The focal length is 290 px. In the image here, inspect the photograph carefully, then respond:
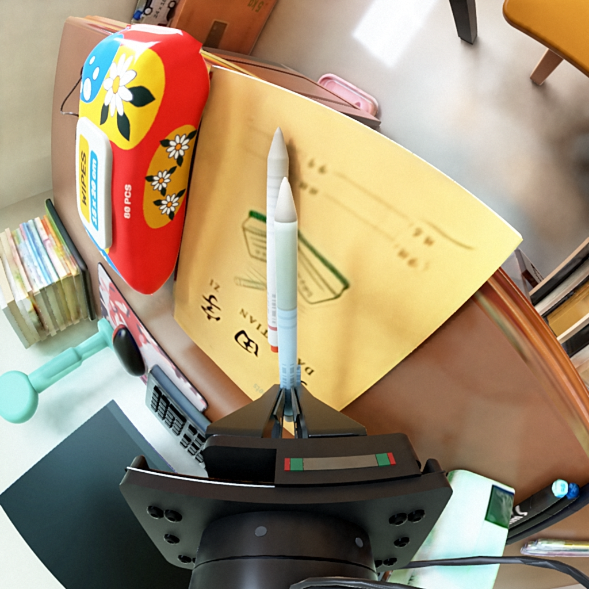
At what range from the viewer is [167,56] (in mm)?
107

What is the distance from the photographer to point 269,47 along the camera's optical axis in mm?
790

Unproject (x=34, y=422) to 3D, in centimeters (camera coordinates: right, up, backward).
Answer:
(-53.2, -26.2, -39.6)

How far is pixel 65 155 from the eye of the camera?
337 mm

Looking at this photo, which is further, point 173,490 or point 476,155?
point 476,155

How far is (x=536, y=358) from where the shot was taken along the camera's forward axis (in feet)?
0.373

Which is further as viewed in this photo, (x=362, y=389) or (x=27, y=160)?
(x=27, y=160)

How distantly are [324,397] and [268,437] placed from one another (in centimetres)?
11.4

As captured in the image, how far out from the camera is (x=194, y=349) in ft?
1.010

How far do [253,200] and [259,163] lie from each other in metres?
0.024

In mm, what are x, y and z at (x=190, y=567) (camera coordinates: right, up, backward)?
(-44, -116, -81)

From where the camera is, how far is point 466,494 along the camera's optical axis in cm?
14.9

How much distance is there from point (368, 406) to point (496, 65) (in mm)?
882

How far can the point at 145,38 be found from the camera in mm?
103

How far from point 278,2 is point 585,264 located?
1180 mm

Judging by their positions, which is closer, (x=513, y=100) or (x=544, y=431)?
(x=544, y=431)

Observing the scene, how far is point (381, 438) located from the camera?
0.086m
